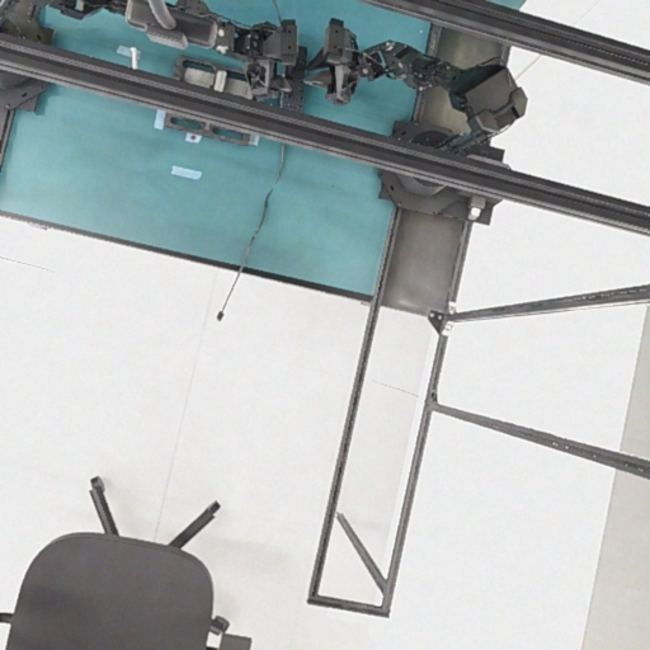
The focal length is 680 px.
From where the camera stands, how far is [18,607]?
5.490 feet

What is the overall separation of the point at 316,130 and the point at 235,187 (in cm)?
103.4

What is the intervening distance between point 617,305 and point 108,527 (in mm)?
1693

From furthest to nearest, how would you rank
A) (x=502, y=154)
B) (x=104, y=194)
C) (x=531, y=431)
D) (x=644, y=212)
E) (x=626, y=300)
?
(x=502, y=154) > (x=104, y=194) > (x=531, y=431) > (x=626, y=300) > (x=644, y=212)

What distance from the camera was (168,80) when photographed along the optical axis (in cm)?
50.1

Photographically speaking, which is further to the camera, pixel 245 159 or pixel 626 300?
pixel 245 159

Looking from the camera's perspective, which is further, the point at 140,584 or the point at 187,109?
the point at 140,584

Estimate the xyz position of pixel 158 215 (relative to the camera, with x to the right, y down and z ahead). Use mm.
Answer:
(-366, -241, 1499)

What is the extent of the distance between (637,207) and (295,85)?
1.116m

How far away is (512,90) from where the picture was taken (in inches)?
44.37

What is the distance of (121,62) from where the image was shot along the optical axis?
4.922 ft

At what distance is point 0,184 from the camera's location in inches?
57.31

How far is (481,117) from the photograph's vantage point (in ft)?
3.661

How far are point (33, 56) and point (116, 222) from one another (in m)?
1.022

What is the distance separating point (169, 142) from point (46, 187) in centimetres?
27.9

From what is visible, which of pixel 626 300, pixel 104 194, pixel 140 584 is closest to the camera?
pixel 626 300

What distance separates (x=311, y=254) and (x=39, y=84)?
0.679 metres

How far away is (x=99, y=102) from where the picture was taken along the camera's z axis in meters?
1.491

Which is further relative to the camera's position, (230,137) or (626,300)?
(230,137)

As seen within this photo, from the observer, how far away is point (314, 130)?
0.520 meters

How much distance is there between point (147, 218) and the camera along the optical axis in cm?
149.6

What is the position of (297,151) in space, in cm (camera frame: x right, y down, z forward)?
(-6.2, -39.1, 154.5)

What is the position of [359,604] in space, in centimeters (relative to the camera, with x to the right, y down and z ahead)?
(7.7, 61.9, 151.4)
